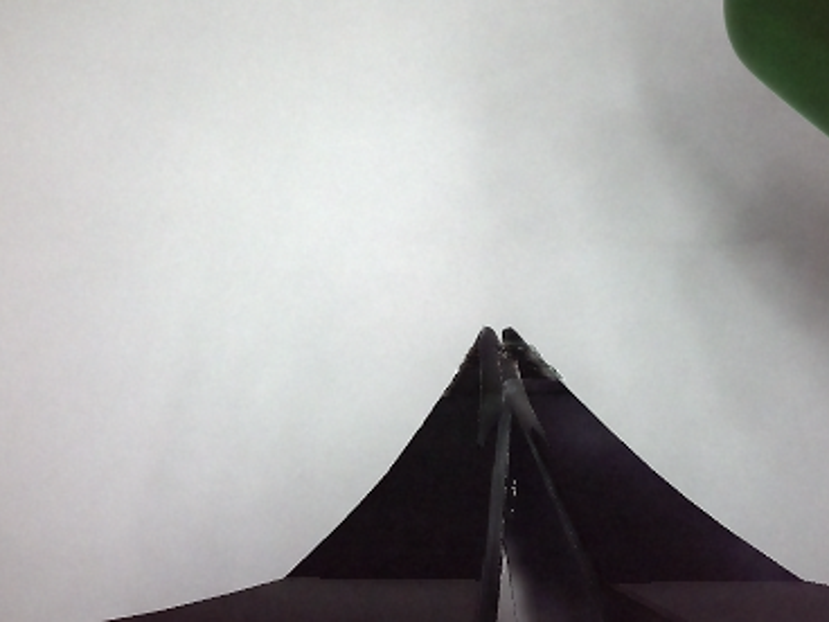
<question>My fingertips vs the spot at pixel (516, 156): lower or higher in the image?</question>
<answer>Lower</answer>
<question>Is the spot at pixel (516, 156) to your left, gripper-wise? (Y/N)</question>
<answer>N</answer>
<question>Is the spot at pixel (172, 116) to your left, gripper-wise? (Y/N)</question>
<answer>Y</answer>
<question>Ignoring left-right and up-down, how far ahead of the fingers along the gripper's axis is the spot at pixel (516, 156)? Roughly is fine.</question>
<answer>Around 10 cm</answer>
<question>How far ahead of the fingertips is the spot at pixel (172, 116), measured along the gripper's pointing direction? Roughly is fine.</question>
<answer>Around 11 cm</answer>
